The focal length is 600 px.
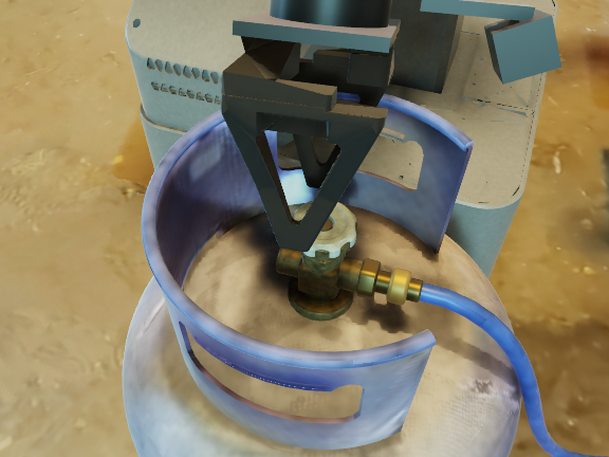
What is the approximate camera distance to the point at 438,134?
1.262 ft

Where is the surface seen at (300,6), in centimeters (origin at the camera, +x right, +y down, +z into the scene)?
(-0.2, -9.7, 26.4)

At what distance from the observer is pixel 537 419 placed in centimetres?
45.8

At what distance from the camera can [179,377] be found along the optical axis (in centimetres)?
39.2

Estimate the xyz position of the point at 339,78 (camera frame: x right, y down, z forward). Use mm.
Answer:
(20, -86, 348)

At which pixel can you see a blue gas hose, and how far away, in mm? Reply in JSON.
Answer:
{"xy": [537, 422], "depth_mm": 462}

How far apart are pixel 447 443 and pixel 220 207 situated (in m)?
0.219

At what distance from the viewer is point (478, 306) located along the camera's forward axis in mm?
370

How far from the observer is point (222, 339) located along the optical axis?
281 mm

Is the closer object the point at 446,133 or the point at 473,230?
the point at 446,133

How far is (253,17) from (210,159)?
0.145 metres

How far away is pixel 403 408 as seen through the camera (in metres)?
0.338

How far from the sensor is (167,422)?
0.386m

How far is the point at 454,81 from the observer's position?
83.1cm

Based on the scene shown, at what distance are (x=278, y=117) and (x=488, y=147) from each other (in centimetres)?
54.7

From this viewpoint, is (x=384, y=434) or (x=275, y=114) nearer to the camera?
(x=275, y=114)

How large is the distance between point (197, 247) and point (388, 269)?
0.450 feet

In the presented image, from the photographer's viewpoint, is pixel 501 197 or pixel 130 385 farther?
pixel 501 197
